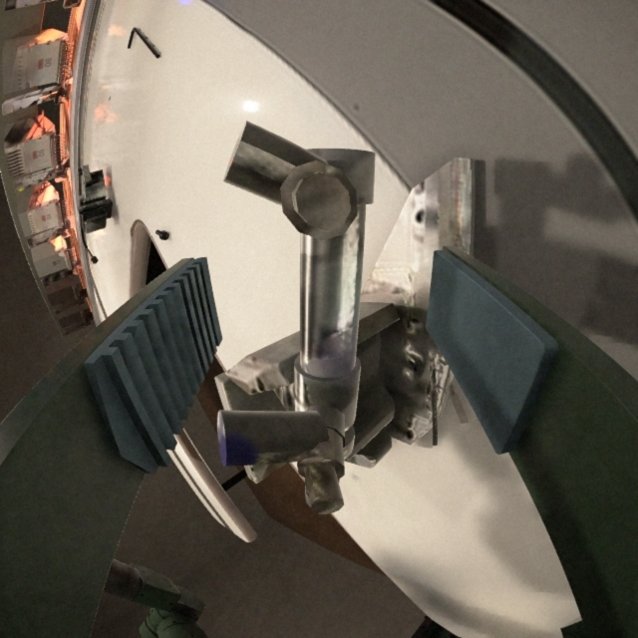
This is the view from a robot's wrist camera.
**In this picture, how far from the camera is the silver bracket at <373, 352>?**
Approximately 115 mm.

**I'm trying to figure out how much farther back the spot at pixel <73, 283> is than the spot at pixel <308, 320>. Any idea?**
Approximately 1203 mm.

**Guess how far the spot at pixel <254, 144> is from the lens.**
Approximately 38 mm.

